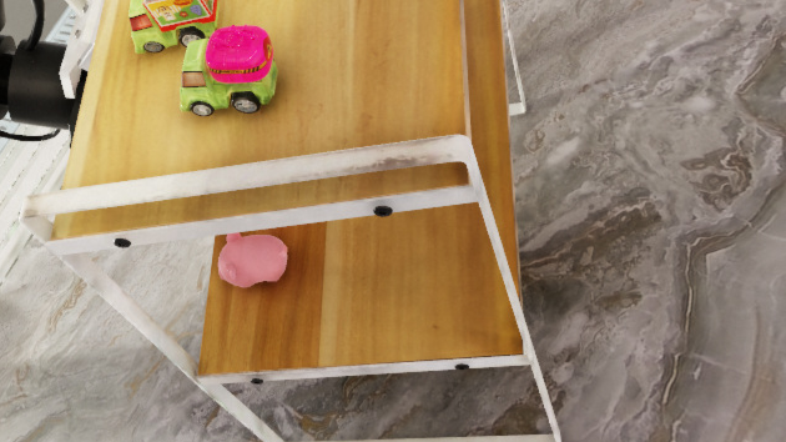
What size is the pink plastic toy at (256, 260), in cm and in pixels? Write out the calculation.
Physical span ≈ 4.3 cm
Endpoints: (218, 258), (286, 263)
Apparent span = √((286 − 218)² + (263 − 258)²) = 68 px
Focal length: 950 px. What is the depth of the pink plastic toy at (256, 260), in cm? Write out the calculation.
Distance from the camera = focal length × physical span ÷ apparent span = 950 × 4.3 ÷ 68 = 60.1 cm
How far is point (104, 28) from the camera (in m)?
0.51
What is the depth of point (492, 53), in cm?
64.0
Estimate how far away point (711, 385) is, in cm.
63.4
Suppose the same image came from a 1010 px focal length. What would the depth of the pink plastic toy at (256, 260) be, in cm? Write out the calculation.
Distance from the camera = focal length × physical span ÷ apparent span = 1010 × 4.3 ÷ 68 = 63.9 cm
